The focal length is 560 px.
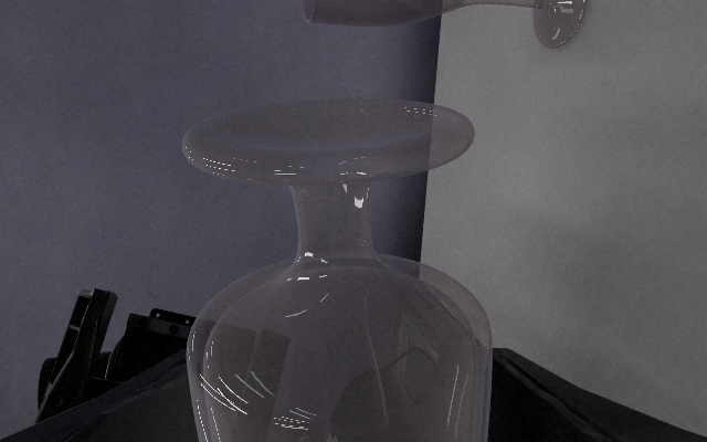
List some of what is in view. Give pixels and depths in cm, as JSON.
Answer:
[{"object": "clear wine glass", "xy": [430, 337], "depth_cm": 10.9}]

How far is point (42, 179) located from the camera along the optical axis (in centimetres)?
66.5

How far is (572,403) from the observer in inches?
3.92

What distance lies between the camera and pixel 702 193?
1.110ft

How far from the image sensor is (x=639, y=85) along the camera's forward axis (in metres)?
0.38

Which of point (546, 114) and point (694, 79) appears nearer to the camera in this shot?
point (694, 79)

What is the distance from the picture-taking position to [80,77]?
64.5 cm

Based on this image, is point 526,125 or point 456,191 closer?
point 526,125

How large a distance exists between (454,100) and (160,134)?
14.13 inches

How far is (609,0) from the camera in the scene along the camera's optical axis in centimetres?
40.8

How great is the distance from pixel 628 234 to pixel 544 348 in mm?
148

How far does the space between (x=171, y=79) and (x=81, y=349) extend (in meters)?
0.45

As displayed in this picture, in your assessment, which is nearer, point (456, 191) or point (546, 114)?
point (546, 114)

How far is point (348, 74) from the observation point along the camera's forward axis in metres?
0.73

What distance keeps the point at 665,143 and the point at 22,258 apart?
2.281 ft

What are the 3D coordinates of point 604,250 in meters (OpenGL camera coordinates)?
(0.190, -0.022, -0.421)

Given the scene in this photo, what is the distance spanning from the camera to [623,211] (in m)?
0.40

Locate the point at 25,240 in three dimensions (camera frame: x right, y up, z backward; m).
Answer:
(-0.399, -0.024, -0.680)
